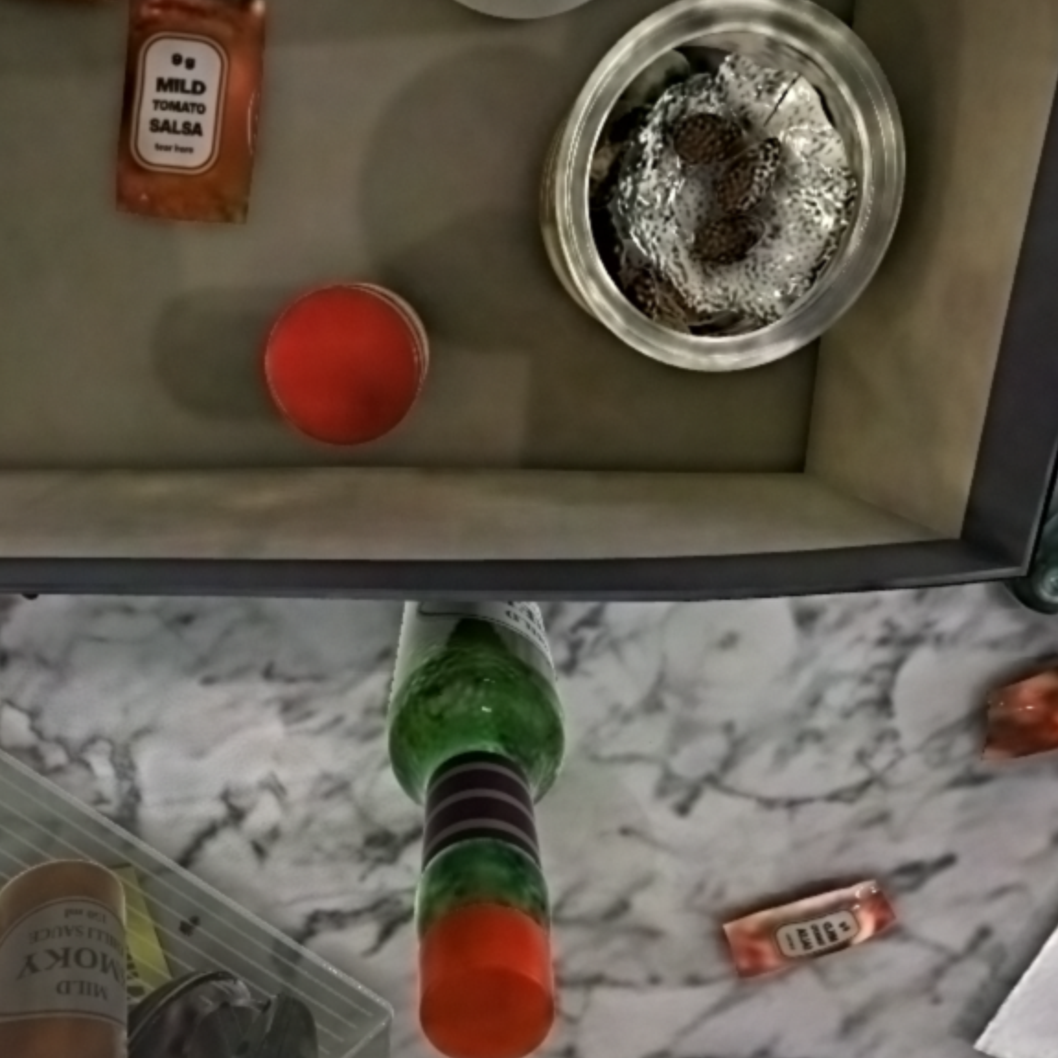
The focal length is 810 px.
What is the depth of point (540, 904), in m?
0.150
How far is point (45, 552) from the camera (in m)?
0.201
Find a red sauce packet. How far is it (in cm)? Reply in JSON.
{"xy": [221, 28], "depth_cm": 24.0}
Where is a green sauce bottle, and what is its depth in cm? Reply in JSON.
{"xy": [510, 724], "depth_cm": 19.8}
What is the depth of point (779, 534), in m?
0.213
